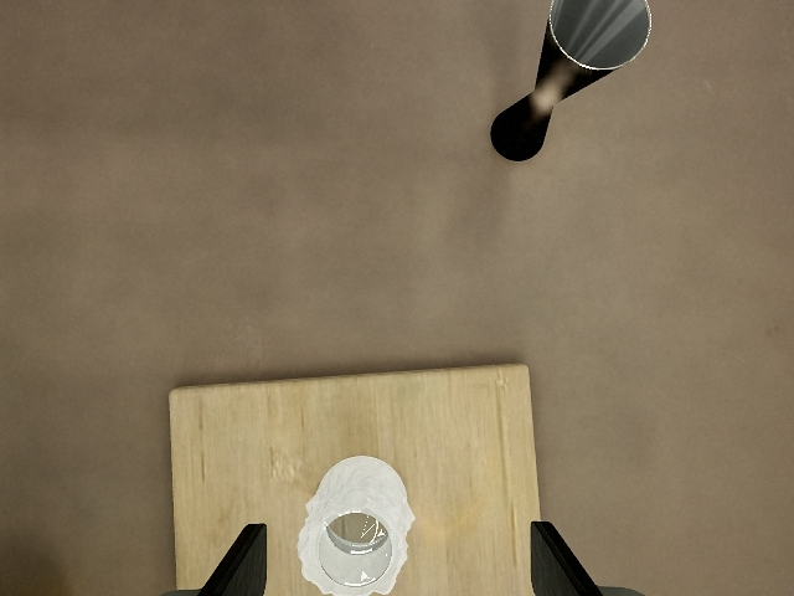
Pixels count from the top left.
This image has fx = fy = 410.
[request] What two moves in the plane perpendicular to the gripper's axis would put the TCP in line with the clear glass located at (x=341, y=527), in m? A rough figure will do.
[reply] Move 0.03 m to the left and 0.04 m down.
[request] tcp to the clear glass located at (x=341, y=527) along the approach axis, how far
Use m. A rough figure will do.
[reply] Close to 0.07 m.
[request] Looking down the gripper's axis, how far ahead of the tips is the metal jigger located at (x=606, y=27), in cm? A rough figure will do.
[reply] About 5 cm along the axis.
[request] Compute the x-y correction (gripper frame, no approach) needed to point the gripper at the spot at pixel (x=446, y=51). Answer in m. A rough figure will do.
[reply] To center the spot at pixel (x=446, y=51) on the tool axis, the gripper moves 0.04 m to the right and 0.26 m up.
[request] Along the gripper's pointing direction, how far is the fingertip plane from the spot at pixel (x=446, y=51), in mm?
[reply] Approx. 150 mm.
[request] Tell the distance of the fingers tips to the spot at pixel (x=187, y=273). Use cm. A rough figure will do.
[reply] My estimate: 23 cm.
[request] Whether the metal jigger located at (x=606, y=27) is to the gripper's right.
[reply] Yep.
